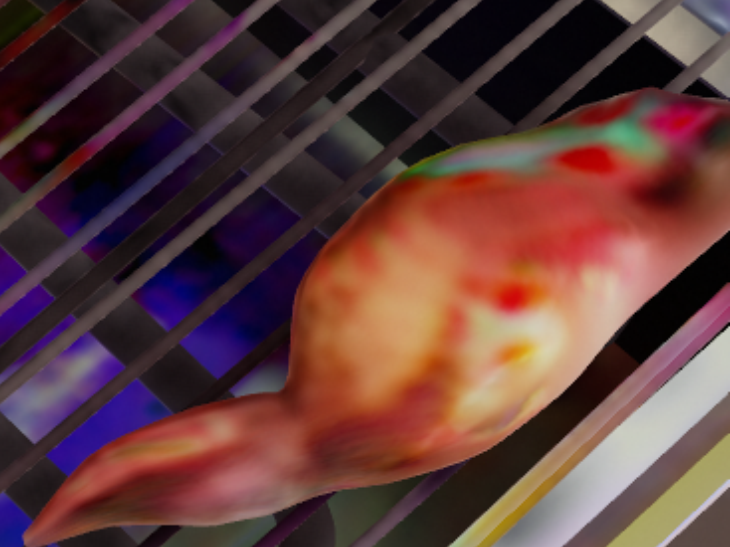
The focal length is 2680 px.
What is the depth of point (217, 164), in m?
0.610
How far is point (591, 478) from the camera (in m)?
0.547
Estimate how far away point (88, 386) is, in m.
0.774
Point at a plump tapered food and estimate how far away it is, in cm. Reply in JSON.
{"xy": [591, 213], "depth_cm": 52.8}
